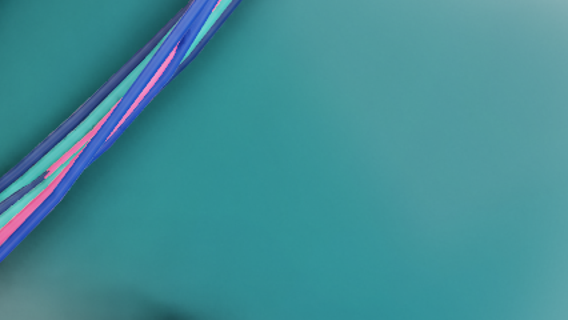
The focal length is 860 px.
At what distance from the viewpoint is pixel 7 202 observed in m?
0.09

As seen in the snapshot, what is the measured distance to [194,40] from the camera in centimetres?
8.6

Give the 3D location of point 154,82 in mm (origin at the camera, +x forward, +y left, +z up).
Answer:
(87, 13, 8)

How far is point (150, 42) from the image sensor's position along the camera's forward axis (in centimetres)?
8.9

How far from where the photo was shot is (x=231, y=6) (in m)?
0.09

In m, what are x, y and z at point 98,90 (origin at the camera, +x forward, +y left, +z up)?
(0.089, 0.019, 0.007)

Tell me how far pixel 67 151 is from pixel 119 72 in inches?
0.39

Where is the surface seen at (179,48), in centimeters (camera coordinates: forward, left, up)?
(8.6, 1.1, 1.1)

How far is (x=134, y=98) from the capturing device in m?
0.09

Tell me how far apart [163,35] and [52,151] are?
0.02 metres

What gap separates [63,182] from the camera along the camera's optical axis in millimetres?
87

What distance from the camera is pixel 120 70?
89 millimetres

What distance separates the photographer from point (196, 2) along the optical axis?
0.09 m

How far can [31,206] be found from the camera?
0.09 metres
